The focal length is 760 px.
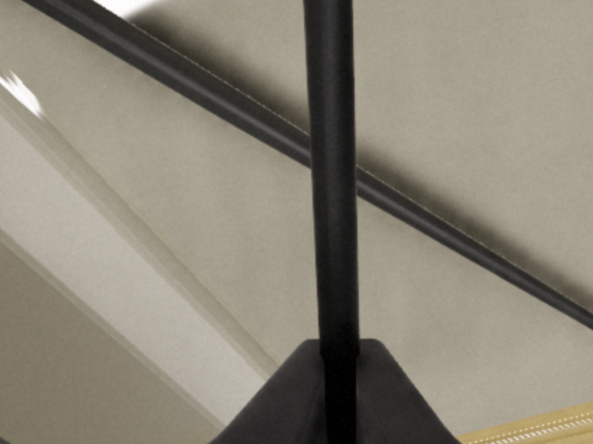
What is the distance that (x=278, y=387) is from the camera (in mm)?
77

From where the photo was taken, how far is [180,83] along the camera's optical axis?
0.168m

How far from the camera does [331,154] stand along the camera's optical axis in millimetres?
69

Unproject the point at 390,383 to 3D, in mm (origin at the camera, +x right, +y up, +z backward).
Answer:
(10, -17, -78)

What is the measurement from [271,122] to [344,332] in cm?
9.9

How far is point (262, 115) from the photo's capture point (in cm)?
17.5

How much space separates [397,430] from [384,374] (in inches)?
0.63

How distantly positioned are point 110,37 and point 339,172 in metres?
0.106

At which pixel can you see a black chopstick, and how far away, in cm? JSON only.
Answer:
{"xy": [52, 0], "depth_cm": 15.7}

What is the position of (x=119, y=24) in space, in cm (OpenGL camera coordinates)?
(-3.6, 4.0, -16.3)

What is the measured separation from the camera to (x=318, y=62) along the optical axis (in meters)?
0.063

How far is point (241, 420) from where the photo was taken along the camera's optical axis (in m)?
0.068

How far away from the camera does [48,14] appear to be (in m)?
0.160

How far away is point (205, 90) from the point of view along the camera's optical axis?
169mm
